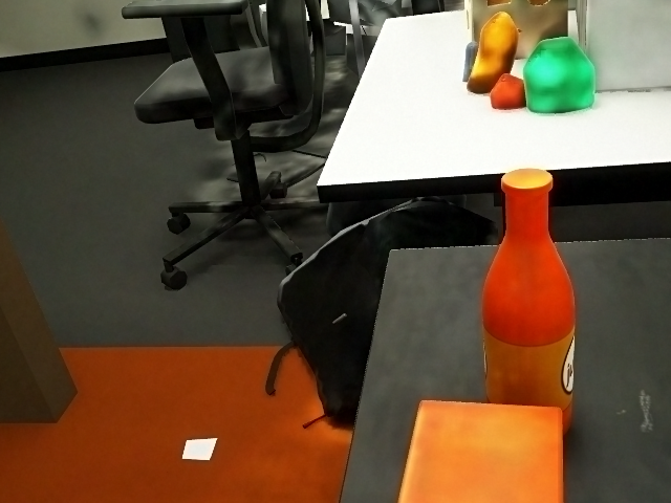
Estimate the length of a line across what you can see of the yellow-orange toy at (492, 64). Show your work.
True size ≈ 10.4 cm
Endpoints: (485, 93), (506, 13)
Size in the image = √((506 − 485)² + (93 − 13)²) = 83 px
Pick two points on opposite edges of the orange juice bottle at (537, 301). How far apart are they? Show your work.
True size ≈ 3.2 cm
Endpoints: (482, 301), (574, 301)
Size in the image = 574 − 482 = 92 px
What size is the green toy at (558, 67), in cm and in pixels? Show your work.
True size ≈ 8.7 cm
Endpoints: (558, 37), (558, 112)
Size in the image = 112 − 37 = 75 px
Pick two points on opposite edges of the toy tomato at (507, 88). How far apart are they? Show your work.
True size ≈ 4.5 cm
Endpoints: (507, 73), (507, 110)
Size in the image = 110 − 73 = 37 px
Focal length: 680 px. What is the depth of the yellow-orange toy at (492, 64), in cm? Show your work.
Depth = focal length × true size ÷ size in the image = 680 × 10.4 ÷ 83 = 85.2 cm
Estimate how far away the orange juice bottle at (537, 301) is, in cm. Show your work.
Depth = focal length × true size ÷ size in the image = 680 × 3.2 ÷ 92 = 23.7 cm
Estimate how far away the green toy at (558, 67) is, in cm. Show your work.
Depth = focal length × true size ÷ size in the image = 680 × 8.7 ÷ 75 = 78.9 cm
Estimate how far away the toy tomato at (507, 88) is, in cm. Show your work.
Depth = focal length × true size ÷ size in the image = 680 × 4.5 ÷ 37 = 82.7 cm
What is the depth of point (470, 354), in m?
0.323
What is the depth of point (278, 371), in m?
1.517
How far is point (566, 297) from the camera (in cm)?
23.9
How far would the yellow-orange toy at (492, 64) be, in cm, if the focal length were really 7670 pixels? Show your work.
Depth = focal length × true size ÷ size in the image = 7670 × 10.4 ÷ 83 = 961.1 cm
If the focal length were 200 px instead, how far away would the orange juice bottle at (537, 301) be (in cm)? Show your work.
Depth = focal length × true size ÷ size in the image = 200 × 3.2 ÷ 92 = 7.0 cm
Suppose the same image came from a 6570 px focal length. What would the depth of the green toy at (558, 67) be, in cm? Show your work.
Depth = focal length × true size ÷ size in the image = 6570 × 8.7 ÷ 75 = 762.1 cm
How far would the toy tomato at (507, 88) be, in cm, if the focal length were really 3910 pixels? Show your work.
Depth = focal length × true size ÷ size in the image = 3910 × 4.5 ÷ 37 = 475.5 cm
